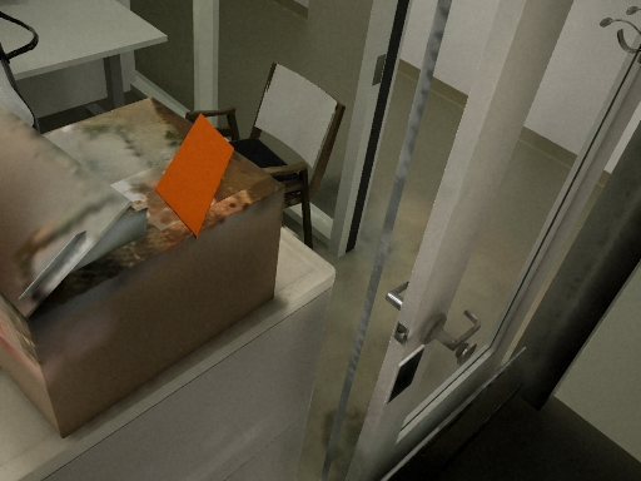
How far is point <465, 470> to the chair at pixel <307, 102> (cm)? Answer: around 163.2 cm
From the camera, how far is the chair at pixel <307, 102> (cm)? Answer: around 271.4 cm
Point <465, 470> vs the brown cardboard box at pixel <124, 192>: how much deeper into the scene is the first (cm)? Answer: around 172.0 cm
